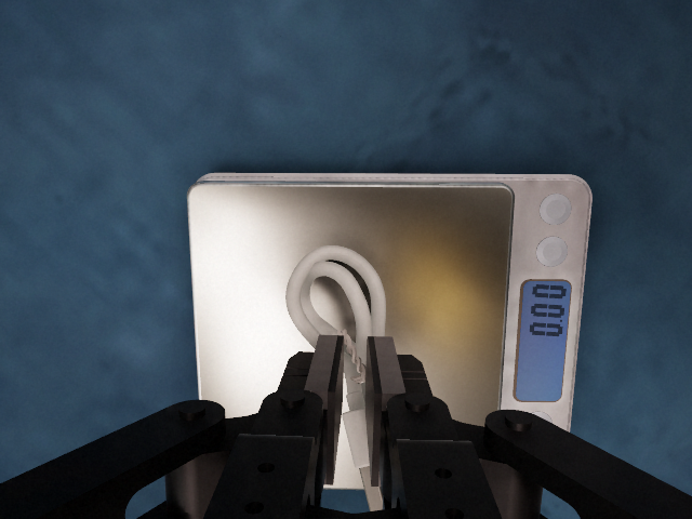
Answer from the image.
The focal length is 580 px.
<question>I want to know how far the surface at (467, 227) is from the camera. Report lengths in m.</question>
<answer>The surface at (467, 227) sits about 0.169 m away.</answer>
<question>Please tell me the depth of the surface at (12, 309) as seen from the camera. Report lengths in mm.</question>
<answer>Maybe 198 mm.</answer>
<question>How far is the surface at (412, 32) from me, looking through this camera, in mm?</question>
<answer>Depth: 175 mm.</answer>
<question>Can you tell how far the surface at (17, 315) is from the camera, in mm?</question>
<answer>It's 198 mm away.</answer>
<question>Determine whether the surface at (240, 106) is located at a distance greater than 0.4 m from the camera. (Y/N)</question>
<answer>N</answer>
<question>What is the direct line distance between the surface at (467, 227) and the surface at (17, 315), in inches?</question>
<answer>~6.0 in</answer>
